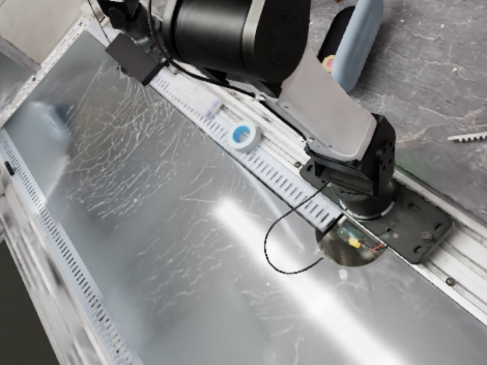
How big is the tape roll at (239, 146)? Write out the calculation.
Real size ≈ 4.9 cm
Edge pixels: (233, 148), (254, 126)
Apparent size = sqrt((254 - 233)^2 + (148 - 126)^2) = 30 px
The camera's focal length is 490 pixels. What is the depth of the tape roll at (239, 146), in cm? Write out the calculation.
Distance = focal length * real size / apparent size = 490 * 4.9 / 30 = 80.0 cm
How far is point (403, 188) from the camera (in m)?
0.618
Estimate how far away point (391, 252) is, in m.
0.617
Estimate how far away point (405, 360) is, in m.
0.559
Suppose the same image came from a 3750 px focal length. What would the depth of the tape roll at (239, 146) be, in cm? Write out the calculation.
Distance = focal length * real size / apparent size = 3750 * 4.9 / 30 = 612.5 cm
